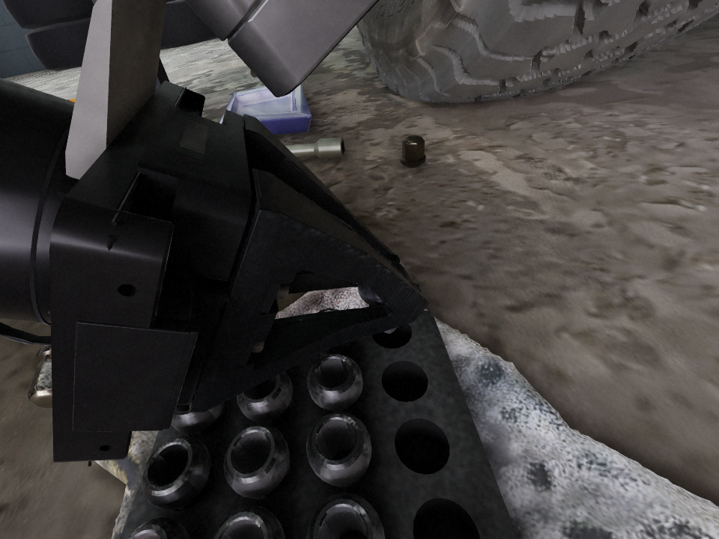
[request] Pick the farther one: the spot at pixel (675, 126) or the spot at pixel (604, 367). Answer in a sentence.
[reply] I think the spot at pixel (675, 126).
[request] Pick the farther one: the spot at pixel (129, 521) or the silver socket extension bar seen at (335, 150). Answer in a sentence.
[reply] I think the silver socket extension bar seen at (335, 150).
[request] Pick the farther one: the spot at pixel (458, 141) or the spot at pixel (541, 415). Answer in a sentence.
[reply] I think the spot at pixel (458, 141).
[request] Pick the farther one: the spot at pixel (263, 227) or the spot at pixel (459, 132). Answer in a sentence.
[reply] I think the spot at pixel (459, 132).
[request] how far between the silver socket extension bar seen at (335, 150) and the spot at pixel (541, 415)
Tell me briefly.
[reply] Looks like 31.5 centimetres.
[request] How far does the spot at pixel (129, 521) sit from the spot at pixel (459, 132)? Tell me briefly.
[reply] About 42.6 centimetres.
